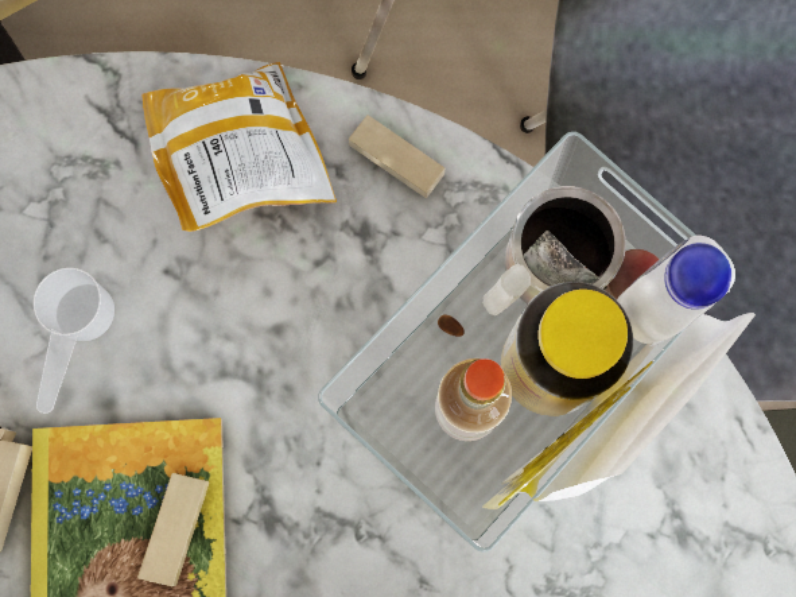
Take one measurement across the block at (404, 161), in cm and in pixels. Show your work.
Actual size: about 7.5 cm
Endpoints: (356, 128), (437, 184)
Size in the image = sqrt((437 - 356)^2 + (184 - 128)^2) = 98 px
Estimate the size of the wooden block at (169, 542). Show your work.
Actual size: about 7.3 cm
Endpoints: (156, 583), (191, 477)
Size in the image = sqrt((191 - 156)^2 + (583 - 477)^2) = 112 px
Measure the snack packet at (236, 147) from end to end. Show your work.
Actual size: about 11.6 cm
Endpoints: (155, 166), (310, 130)
Size in the image = sqrt((310 - 155)^2 + (166 - 130)^2) = 159 px
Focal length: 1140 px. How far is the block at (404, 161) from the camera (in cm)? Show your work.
Depth = focal length * actual size / size in the image = 1140 * 7.5 / 98 = 87.2 cm
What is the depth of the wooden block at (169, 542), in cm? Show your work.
Depth = focal length * actual size / size in the image = 1140 * 7.3 / 112 = 74.3 cm
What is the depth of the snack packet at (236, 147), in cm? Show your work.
Depth = focal length * actual size / size in the image = 1140 * 11.6 / 159 = 83.2 cm
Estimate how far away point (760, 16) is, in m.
1.252
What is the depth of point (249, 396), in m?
0.837
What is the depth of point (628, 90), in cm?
125.3
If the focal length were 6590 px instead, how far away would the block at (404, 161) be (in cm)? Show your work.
Depth = focal length * actual size / size in the image = 6590 * 7.5 / 98 = 504.3 cm
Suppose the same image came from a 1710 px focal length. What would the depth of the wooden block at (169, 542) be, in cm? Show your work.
Depth = focal length * actual size / size in the image = 1710 * 7.3 / 112 = 111.5 cm
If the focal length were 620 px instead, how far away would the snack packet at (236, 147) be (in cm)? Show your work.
Depth = focal length * actual size / size in the image = 620 * 11.6 / 159 = 45.2 cm
